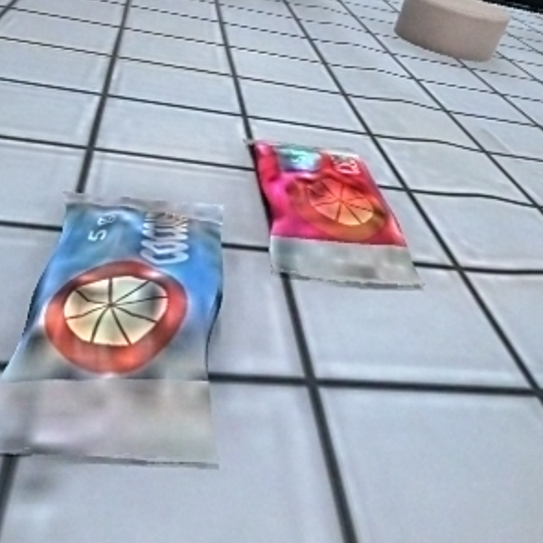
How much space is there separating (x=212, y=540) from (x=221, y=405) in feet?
0.07

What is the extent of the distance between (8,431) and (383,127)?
6.71 inches

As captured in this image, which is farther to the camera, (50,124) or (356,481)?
(50,124)

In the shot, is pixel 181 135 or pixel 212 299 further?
pixel 181 135

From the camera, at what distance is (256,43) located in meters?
0.25

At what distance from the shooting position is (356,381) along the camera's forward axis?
0.10 meters

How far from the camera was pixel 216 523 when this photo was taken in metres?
0.07

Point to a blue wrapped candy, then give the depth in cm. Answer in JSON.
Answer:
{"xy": [140, 328], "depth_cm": 8.6}

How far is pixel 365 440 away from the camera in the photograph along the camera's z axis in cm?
8.8

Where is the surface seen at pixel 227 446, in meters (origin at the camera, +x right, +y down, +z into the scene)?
(-0.007, 0.027, 0.081)

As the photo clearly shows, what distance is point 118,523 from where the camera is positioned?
2.68 inches

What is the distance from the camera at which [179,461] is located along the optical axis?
7.6 centimetres

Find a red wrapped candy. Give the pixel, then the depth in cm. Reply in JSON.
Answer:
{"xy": [323, 221], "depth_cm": 12.7}

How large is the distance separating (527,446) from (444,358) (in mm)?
21

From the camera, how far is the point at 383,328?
11.2 cm

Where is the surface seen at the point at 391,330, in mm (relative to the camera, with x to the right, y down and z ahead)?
(25, 12, 112)

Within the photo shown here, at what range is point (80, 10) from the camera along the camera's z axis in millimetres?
232

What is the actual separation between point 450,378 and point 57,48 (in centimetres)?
17.7

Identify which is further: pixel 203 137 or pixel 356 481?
pixel 203 137
